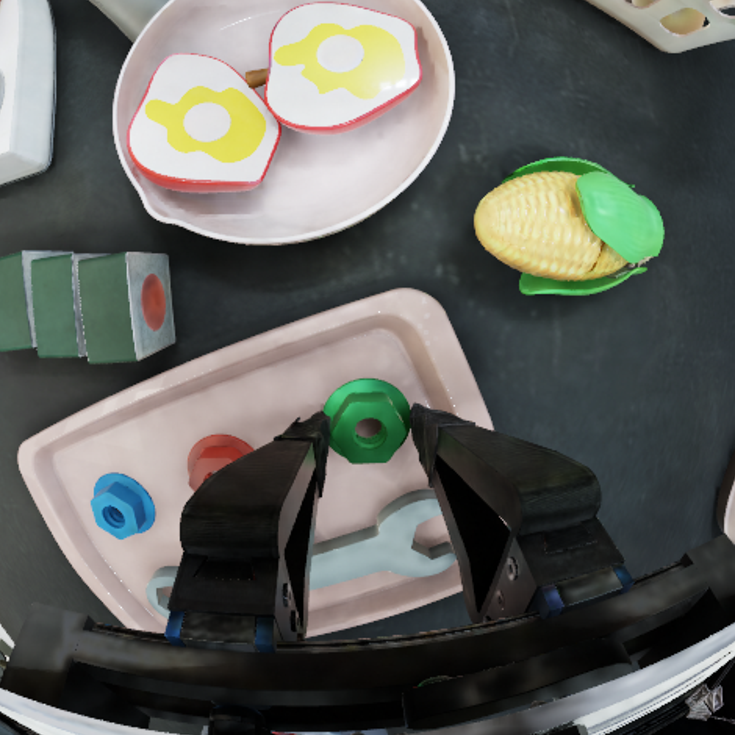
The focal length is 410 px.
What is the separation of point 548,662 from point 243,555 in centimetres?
5.5

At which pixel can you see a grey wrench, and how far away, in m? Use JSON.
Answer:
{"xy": [387, 543], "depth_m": 0.167}

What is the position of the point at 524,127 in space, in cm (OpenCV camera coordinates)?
(6.7, -10.0, 14.3)

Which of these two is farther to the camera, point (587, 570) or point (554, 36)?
point (554, 36)

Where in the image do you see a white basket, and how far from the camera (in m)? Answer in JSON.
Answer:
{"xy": [604, 0], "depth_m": 0.113}

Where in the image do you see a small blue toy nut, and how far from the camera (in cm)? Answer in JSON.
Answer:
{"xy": [139, 516], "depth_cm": 15.7}

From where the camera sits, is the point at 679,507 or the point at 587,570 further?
the point at 679,507

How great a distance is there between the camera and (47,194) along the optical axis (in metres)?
0.131

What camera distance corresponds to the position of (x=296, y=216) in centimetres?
13.7

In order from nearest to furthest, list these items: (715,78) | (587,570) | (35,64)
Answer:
(587,570) < (35,64) < (715,78)

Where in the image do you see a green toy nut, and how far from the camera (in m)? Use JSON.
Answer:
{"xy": [351, 410], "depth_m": 0.139}

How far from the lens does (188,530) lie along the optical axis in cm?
6.7

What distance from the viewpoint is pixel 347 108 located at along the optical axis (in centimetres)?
11.5

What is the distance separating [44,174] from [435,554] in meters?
0.252

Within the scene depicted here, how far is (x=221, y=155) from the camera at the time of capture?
0.114 m

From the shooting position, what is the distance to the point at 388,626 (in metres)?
0.197

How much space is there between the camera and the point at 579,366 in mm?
169

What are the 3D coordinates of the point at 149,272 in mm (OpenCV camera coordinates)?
(-76, -33, 126)

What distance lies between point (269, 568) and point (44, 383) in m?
0.161

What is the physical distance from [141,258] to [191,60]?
0.074m

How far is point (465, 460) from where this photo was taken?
99 mm
